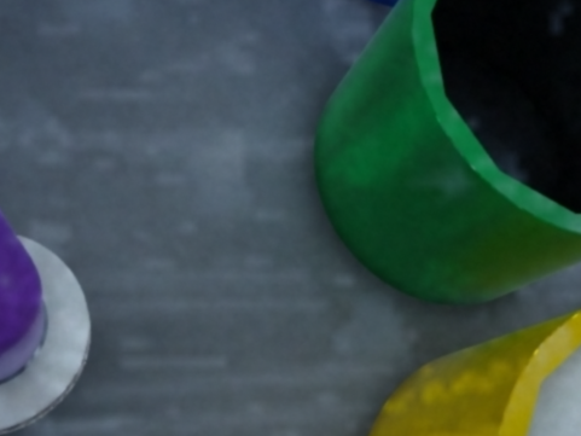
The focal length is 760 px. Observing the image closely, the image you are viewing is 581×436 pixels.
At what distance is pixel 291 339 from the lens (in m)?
0.22

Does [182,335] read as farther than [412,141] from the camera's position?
Yes

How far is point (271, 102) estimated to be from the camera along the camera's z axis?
0.24 m

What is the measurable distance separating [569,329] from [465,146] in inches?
1.80

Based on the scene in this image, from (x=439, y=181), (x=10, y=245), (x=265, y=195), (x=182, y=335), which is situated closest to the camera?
(x=10, y=245)

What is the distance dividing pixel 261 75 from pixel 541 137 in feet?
0.32

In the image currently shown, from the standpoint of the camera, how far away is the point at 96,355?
0.668 feet

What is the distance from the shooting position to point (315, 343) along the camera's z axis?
0.726ft

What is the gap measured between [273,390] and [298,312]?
2.4 centimetres

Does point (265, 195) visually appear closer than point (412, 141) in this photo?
No

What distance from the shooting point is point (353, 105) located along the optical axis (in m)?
0.21

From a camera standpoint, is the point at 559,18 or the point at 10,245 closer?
the point at 10,245

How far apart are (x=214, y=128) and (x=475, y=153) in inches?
3.67

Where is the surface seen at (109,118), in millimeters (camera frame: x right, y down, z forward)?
(-52, -29, 226)

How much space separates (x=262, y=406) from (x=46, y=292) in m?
0.08

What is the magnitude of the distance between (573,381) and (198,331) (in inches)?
3.95

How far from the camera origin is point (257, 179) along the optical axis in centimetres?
23.3

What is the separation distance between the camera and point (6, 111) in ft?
0.71

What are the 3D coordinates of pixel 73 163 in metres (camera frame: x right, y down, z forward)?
(-0.060, -0.015, 0.218)

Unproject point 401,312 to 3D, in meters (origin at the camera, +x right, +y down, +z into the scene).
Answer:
(0.034, 0.029, 0.232)

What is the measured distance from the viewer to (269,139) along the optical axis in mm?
238

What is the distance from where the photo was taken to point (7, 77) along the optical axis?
0.22 metres

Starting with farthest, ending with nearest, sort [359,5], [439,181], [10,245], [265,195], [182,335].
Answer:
[359,5]
[265,195]
[182,335]
[439,181]
[10,245]
